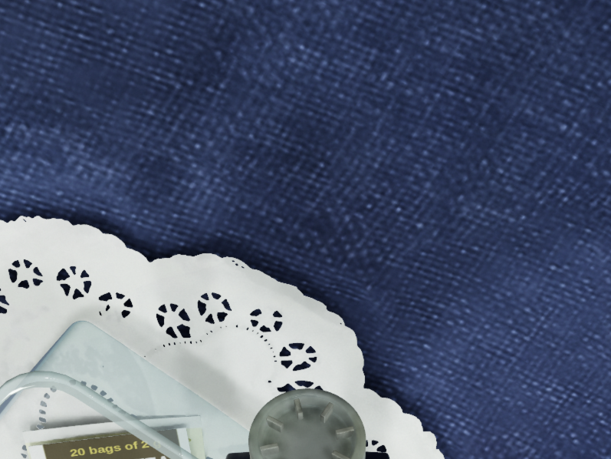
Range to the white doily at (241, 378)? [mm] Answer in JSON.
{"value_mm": 293}
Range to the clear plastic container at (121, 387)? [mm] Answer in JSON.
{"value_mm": 261}
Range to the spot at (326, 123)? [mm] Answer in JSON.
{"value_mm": 272}
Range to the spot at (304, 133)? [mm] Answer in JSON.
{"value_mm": 272}
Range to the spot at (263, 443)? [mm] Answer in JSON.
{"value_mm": 130}
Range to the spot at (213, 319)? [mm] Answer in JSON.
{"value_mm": 282}
